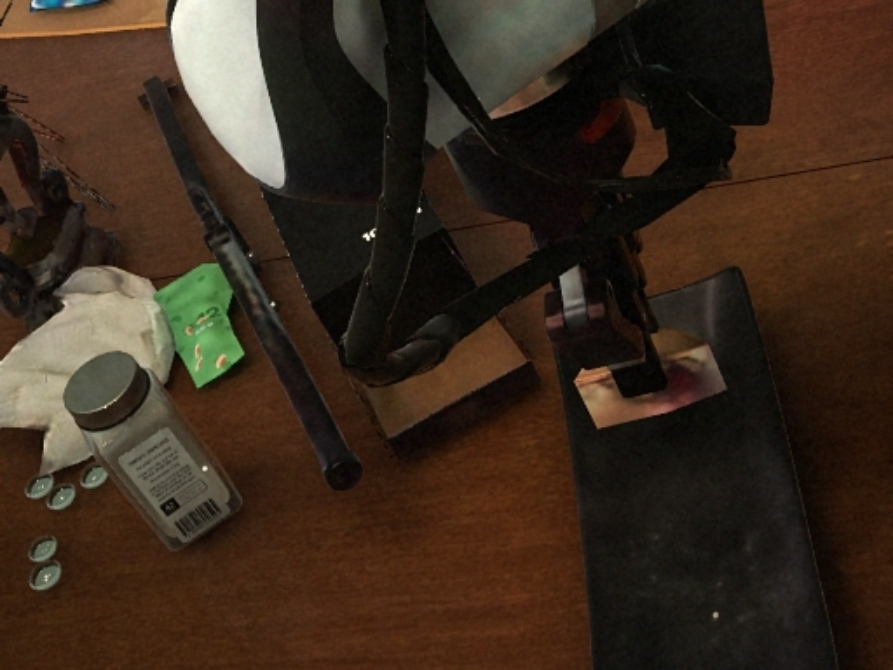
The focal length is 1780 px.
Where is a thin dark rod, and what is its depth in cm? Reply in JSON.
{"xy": [314, 417], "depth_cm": 87.1}
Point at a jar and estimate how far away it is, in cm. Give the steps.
Pixel: (159, 480)
Edges: (122, 490), (198, 433)
Size in pixels = √((198 - 122)² + (490 - 433)²) = 95 px
Real size ≈ 4.8 cm
Depth = focal length · real size / size in pixels = 1780 · 4.8 / 95 = 89.9 cm
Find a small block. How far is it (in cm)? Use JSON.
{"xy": [684, 369], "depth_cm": 80.0}
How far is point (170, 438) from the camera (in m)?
0.885
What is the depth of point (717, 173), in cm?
61.1
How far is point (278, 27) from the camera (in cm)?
48.4
